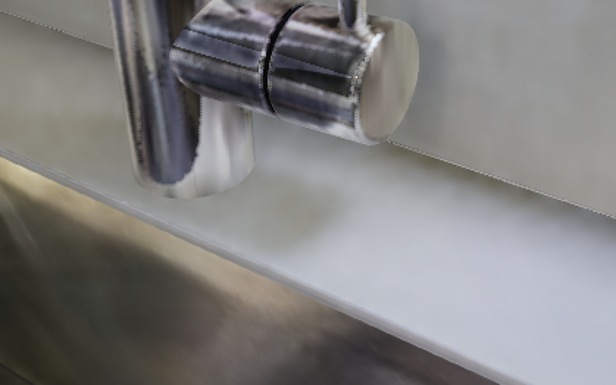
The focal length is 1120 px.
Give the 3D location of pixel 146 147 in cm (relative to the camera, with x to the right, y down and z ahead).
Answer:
(-6.5, -1.8, 45.2)

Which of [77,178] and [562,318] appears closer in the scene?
[562,318]

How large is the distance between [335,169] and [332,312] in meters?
0.084

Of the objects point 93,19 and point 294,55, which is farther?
point 93,19

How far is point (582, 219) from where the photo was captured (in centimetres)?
43.2

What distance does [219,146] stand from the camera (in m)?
0.451

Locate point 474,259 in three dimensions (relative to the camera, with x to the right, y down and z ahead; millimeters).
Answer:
(61, 25, 416)

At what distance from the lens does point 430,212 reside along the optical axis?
0.442 metres

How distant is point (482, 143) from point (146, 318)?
166mm

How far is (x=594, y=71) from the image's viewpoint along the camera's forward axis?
40.5 cm

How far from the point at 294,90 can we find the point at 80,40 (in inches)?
9.21

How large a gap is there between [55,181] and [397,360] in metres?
0.181

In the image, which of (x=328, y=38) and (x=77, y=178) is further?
(x=77, y=178)

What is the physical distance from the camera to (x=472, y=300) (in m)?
0.397

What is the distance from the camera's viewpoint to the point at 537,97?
0.427m

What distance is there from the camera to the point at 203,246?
17.31 inches

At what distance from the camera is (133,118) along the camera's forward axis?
1.471 feet

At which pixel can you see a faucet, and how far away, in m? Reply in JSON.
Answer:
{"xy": [206, 88], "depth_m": 0.423}
